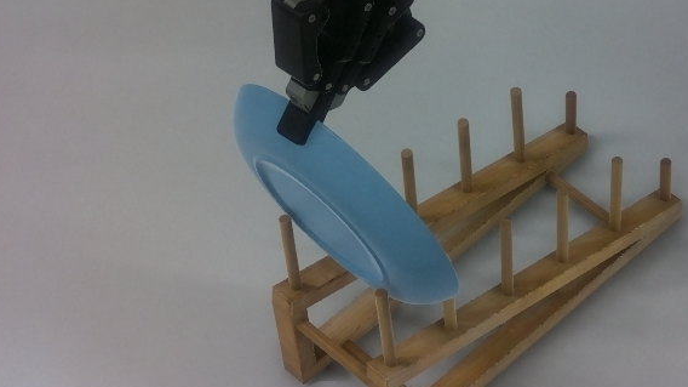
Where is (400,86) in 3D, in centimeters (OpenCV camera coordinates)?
(4.6, -8.6, 188.2)

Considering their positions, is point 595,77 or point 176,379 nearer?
point 176,379

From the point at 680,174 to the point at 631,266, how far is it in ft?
0.32

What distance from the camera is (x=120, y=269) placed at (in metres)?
1.79

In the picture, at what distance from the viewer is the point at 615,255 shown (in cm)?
173.1

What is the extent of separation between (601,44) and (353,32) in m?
0.51

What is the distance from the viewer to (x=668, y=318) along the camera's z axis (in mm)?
1708

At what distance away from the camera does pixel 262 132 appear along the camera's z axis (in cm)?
148.7

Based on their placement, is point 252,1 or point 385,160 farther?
point 252,1

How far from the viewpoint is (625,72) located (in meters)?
1.87

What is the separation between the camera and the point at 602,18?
1910 millimetres

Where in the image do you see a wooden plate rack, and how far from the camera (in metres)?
[582, 256], 1.693 metres

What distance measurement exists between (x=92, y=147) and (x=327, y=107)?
0.46m

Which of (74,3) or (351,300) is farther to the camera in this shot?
(74,3)

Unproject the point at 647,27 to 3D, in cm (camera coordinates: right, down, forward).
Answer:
(24.9, -13.6, 189.9)

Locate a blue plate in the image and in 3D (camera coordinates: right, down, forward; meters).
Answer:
(328,182), at (-0.009, -0.007, 1.457)

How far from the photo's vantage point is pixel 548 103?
1.85 metres

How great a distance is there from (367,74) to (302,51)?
7.3 centimetres

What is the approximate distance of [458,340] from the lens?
161.7cm
